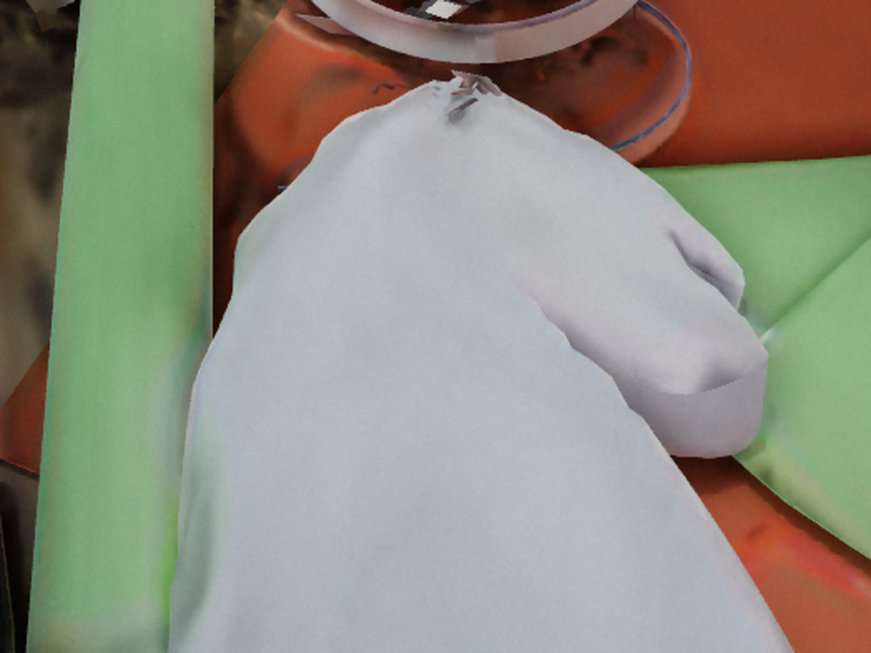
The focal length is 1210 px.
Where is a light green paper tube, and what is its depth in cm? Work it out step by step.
Location: (103, 434)
Opposite edges: (55, 290), (212, 302)
Apparent size = sqrt((212 - 55)^2 + (302 - 290)^2) = 157 px
Real size ≈ 2.7 cm
Depth = focal length * real size / apparent size = 1210 * 2.7 / 157 = 20.8 cm
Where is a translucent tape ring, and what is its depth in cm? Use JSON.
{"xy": [359, 14], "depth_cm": 25.6}
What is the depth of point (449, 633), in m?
0.163
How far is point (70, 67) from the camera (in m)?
0.264
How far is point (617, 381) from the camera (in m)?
0.197
